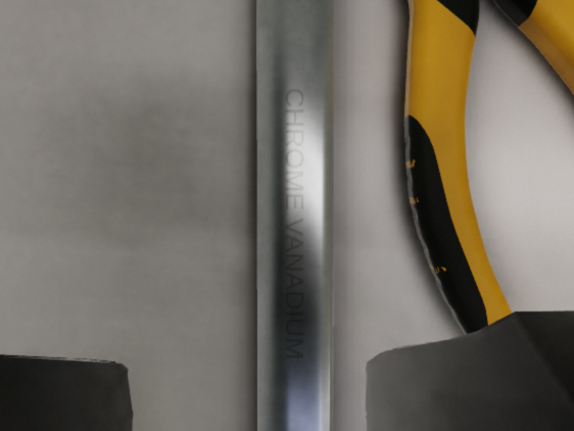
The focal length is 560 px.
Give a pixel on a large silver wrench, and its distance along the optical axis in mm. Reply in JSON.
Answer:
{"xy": [305, 340], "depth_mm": 126}

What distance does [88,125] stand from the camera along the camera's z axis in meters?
0.14

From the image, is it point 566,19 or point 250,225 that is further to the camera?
point 250,225

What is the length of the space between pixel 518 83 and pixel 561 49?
1.3 cm

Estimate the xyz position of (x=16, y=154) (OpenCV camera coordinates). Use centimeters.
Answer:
(-6.5, -1.5, 14.0)

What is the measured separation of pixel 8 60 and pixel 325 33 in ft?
0.25

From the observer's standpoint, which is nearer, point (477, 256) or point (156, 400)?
point (477, 256)

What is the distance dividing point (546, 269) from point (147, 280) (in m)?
0.10

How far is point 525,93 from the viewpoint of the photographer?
0.13 meters

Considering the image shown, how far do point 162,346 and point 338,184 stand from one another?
58 millimetres

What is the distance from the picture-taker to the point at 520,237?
13.1 centimetres

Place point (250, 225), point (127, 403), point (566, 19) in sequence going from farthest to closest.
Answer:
point (250, 225), point (566, 19), point (127, 403)

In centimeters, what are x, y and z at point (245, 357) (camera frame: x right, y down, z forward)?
(-1.0, 3.4, 13.8)

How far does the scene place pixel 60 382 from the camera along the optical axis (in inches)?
2.53

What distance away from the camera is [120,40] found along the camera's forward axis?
5.39 inches

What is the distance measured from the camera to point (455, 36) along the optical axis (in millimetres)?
117

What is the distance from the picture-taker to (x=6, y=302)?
0.14 m

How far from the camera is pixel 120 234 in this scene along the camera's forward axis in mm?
139
